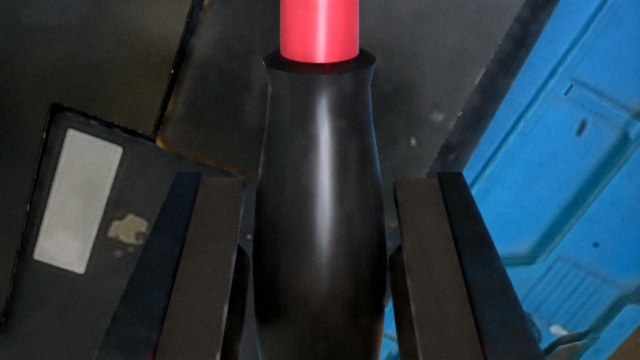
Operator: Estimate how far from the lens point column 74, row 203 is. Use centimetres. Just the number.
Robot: 23.7
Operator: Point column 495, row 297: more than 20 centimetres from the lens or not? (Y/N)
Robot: N
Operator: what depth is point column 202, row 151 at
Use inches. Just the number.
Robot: 8.9
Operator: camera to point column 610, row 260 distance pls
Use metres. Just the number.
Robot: 0.279
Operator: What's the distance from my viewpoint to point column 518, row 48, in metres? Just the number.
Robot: 0.212
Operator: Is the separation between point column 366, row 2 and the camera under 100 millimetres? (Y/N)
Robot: N
